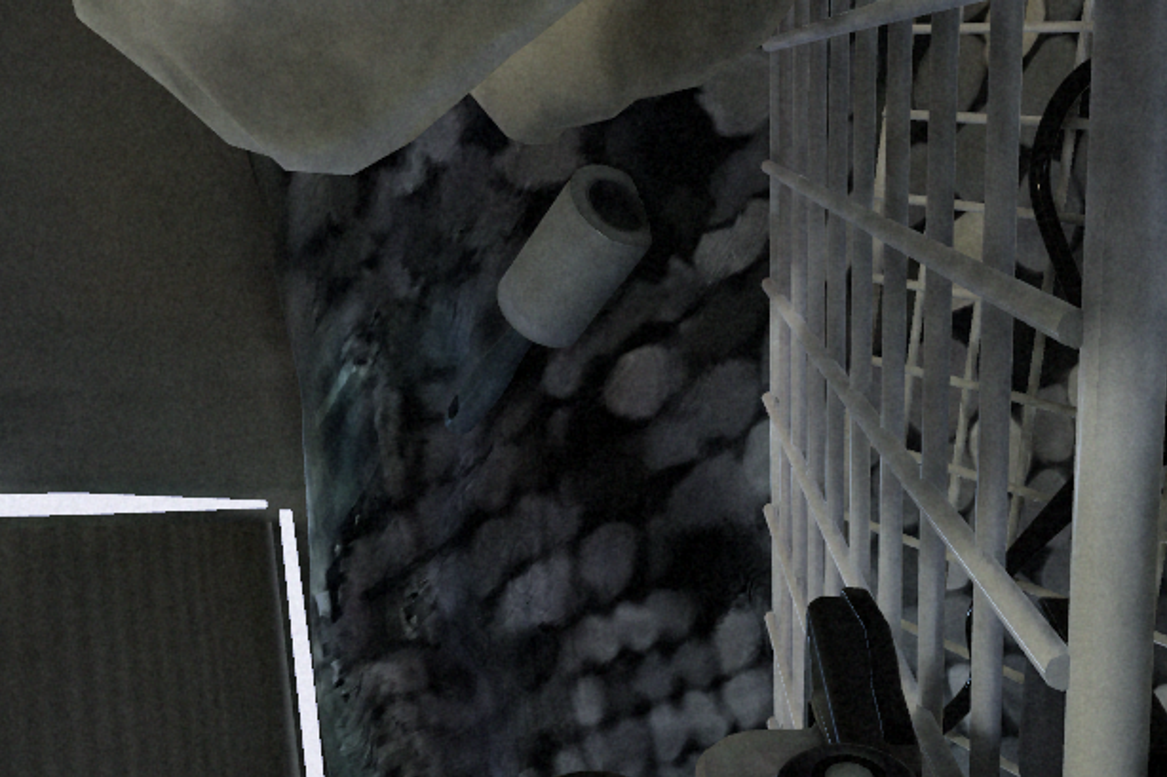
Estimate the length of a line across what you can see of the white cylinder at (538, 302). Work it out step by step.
True size ≈ 5.9 cm
Edges: (502, 277), (581, 332)
Size in the image = √((581 − 502)² + (332 − 277)²) = 96 px
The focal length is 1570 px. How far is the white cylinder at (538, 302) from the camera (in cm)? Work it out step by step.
Depth = focal length × true size ÷ size in the image = 1570 × 5.9 ÷ 96 = 96.5 cm
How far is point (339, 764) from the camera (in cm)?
126.2
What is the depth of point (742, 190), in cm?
85.7
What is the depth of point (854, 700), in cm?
14.1
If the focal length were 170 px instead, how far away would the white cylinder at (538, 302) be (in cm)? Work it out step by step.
Depth = focal length × true size ÷ size in the image = 170 × 5.9 ÷ 96 = 10.4 cm
